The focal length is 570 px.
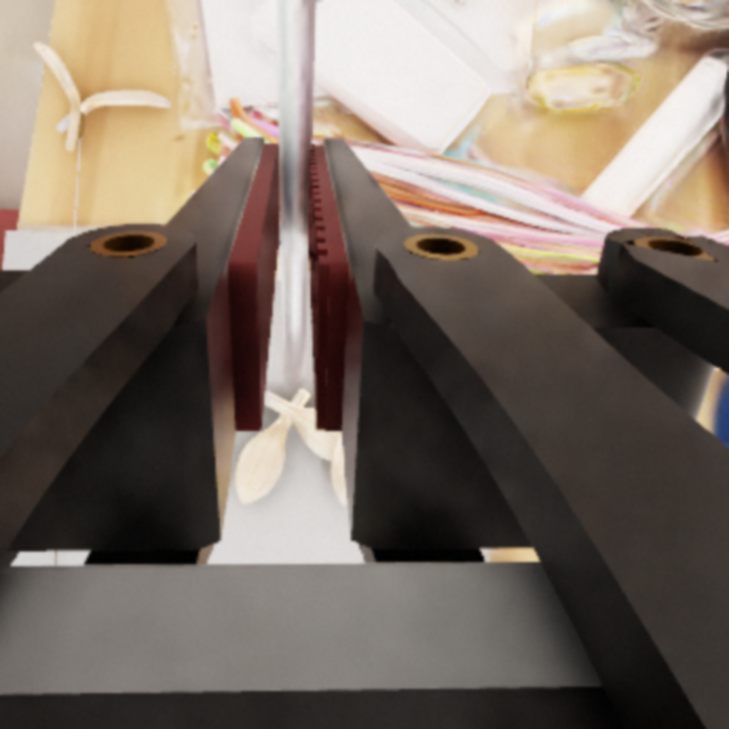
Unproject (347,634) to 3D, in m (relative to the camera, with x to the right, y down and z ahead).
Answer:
(-0.001, 0.010, 0.023)

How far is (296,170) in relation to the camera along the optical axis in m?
0.111

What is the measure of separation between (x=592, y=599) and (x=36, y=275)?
0.037 meters

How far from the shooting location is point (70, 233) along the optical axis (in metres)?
0.323

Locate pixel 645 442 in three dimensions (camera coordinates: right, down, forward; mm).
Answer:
(12, 3, 27)

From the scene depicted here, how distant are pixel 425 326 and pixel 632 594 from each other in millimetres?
20

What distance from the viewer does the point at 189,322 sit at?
42 mm

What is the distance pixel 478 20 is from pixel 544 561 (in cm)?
41.8

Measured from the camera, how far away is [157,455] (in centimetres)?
4.8

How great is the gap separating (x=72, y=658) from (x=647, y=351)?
0.044 metres

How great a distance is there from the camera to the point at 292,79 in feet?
0.314

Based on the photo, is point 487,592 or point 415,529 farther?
point 415,529

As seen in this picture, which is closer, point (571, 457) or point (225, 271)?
point (571, 457)

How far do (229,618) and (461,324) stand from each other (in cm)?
2.0

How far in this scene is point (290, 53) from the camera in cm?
9.2

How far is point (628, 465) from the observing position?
2.5 centimetres

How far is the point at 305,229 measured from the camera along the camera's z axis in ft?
0.410

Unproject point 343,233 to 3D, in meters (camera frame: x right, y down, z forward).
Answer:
(-0.003, -0.016, 0.065)

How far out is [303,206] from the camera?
0.119 meters

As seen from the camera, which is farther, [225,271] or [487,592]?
[225,271]
